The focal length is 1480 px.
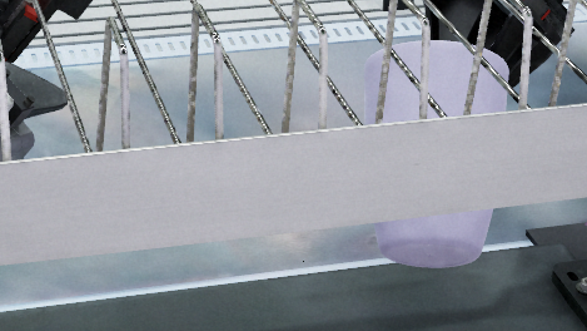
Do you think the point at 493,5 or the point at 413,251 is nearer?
the point at 413,251

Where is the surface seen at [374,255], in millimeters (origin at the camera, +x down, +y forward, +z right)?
(63, 1035, 57)

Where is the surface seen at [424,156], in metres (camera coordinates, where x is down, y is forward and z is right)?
(-0.003, 0.408, 0.036)

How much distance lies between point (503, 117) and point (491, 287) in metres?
0.60

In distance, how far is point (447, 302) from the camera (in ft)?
3.21

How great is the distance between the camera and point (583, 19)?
1.40m

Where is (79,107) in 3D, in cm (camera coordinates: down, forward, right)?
(-4.8, 121.3, -17.6)

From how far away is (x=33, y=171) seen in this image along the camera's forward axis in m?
0.38

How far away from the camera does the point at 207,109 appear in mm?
1218

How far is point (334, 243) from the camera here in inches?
41.18

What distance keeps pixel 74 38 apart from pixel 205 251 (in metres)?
0.36

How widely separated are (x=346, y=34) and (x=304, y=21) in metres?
0.04

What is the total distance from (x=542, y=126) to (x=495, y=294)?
58.8 centimetres

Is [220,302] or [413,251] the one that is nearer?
[413,251]

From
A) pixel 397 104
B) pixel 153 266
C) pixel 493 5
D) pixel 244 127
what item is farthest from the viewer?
pixel 244 127

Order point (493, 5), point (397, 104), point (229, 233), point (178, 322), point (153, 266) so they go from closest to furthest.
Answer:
point (229, 233) → point (397, 104) → point (493, 5) → point (178, 322) → point (153, 266)

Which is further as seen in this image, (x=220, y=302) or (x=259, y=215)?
(x=220, y=302)

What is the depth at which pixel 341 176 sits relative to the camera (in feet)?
1.32

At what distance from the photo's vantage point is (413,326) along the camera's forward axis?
3.136ft

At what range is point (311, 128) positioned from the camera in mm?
1196

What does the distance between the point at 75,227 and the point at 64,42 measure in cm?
94.3

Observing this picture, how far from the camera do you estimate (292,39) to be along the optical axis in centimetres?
41.9

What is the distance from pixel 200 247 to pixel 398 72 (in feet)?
1.00
